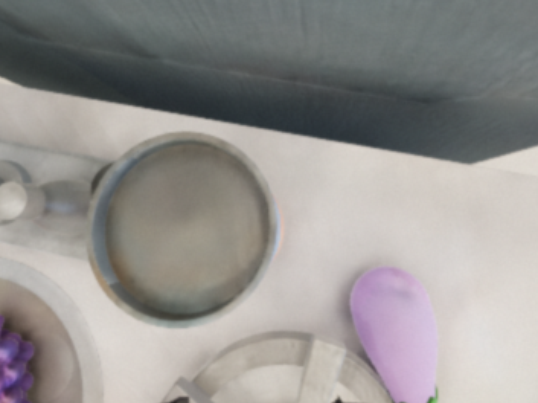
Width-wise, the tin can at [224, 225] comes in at 0.065m.
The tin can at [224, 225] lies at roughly 0.118m from the camera.
